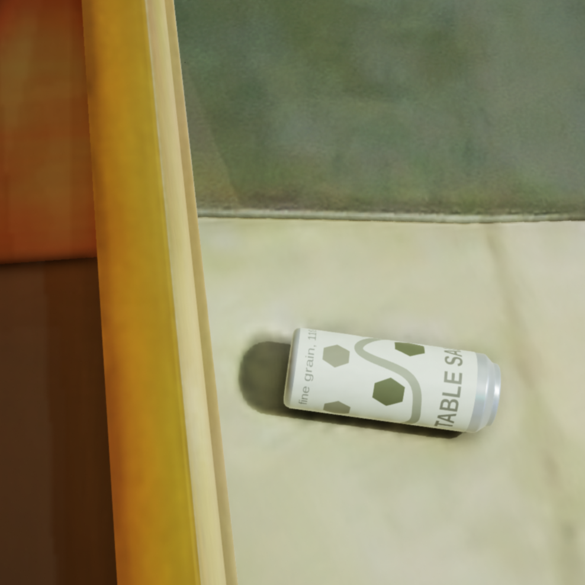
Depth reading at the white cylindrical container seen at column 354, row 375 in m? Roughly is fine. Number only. 0.51
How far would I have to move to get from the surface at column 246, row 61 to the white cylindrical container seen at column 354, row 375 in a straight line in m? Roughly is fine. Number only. 0.21
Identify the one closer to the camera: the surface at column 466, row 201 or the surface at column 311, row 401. surface at column 311, row 401
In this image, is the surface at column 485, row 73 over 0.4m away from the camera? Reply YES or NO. YES
